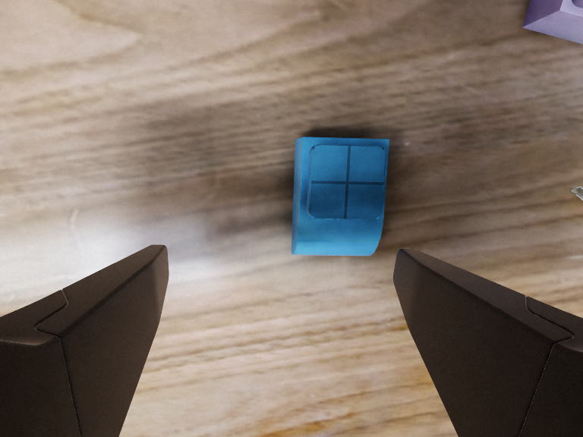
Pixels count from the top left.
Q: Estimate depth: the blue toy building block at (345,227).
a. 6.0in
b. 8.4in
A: a
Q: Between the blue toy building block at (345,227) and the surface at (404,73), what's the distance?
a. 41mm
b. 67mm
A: b
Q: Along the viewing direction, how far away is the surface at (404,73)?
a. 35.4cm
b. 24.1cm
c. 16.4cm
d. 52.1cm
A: c
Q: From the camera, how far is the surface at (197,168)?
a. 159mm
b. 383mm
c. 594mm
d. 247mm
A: a
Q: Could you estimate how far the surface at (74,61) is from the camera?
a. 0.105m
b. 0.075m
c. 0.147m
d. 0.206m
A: c
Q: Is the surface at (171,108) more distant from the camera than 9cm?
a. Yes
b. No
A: a
